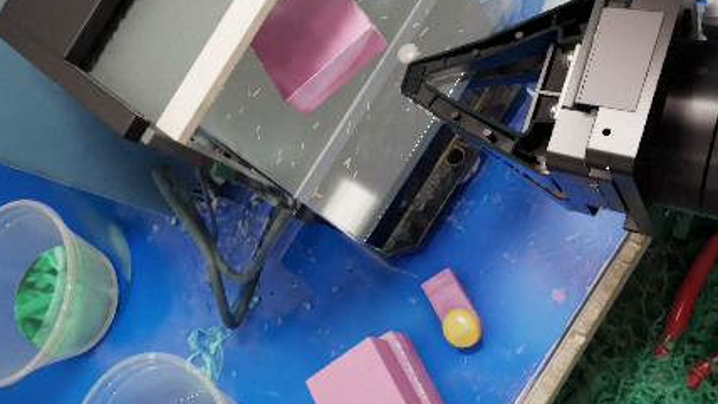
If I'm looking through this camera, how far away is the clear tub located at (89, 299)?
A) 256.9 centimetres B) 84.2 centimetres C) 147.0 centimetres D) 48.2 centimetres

D

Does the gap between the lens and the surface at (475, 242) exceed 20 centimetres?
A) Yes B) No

A

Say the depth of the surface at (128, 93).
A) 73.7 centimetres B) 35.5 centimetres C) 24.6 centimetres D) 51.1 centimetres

C

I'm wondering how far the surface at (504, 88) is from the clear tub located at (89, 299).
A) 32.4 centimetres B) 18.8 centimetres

A

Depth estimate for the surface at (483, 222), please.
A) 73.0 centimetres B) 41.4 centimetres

B

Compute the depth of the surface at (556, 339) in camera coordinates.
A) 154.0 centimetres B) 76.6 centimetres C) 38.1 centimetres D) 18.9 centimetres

C

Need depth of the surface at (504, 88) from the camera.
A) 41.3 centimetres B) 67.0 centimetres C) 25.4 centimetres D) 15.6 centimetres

A

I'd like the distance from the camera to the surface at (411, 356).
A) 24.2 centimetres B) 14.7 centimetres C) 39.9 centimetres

C

